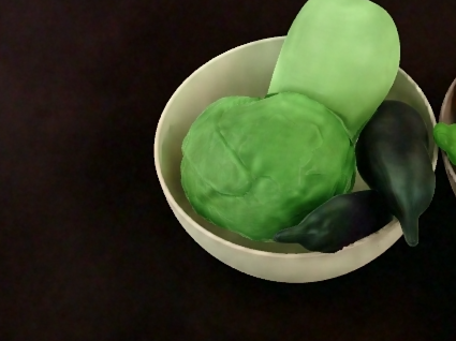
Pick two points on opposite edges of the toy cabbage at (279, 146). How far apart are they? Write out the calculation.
Actual span ≈ 9.7 cm
Endpoints: (192, 207), (330, 112)
Span in pixels = √((330 − 192)² + (207 − 112)²) = 168 px
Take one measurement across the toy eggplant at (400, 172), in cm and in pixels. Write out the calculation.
Actual span ≈ 4.0 cm
Endpoints: (362, 179), (432, 167)
Span in pixels = √((432 − 362)² + (179 − 167)²) = 71 px
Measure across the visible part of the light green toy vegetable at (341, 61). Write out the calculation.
Actual span ≈ 6.9 cm
Endpoints: (287, 34), (390, 87)
Span in pixels = √((390 − 287)² + (87 − 34)²) = 116 px
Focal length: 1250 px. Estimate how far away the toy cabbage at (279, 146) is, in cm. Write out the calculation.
Distance = focal length × actual span / span in pixels = 1250 × 9.7 / 168 = 72.2 cm
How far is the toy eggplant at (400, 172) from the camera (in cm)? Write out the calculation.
Distance = focal length × actual span / span in pixels = 1250 × 4.0 / 71 = 70.4 cm
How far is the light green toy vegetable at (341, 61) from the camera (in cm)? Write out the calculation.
Distance = focal length × actual span / span in pixels = 1250 × 6.9 / 116 = 74.4 cm
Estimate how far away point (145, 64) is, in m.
0.882
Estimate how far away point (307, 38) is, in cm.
72.4
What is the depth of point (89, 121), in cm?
85.2
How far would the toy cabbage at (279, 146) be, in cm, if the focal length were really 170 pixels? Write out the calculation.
Distance = focal length × actual span / span in pixels = 170 × 9.7 / 168 = 9.8 cm
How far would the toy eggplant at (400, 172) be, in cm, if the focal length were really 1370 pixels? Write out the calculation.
Distance = focal length × actual span / span in pixels = 1370 × 4.0 / 71 = 77.2 cm
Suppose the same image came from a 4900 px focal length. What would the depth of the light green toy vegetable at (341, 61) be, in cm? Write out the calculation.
Distance = focal length × actual span / span in pixels = 4900 × 6.9 / 116 = 291.5 cm
